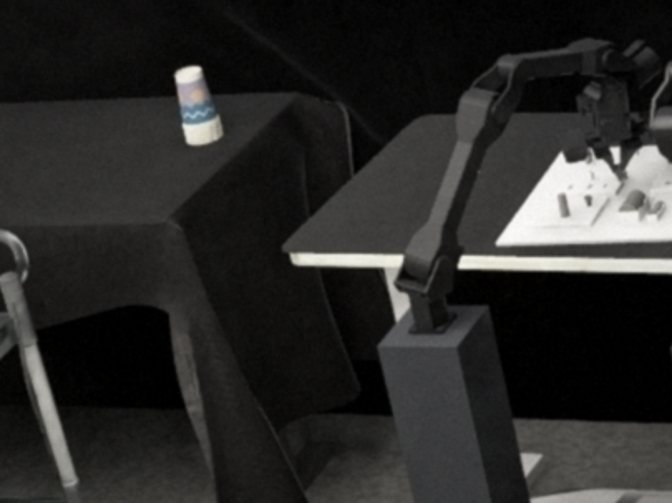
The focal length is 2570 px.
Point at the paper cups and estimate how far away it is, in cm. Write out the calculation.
Location: (198, 95)
Opposite edges: (187, 68), (206, 142)
Apparent size = sqrt((206 - 187)**2 + (142 - 68)**2) = 76 px
Actual size ~ 15.2 cm
Distance from the camera = focal length * actual size / apparent size = 2570 * 15.2 / 76 = 514.0 cm
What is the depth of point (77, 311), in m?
4.83
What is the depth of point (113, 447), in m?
5.76
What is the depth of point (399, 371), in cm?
412.8
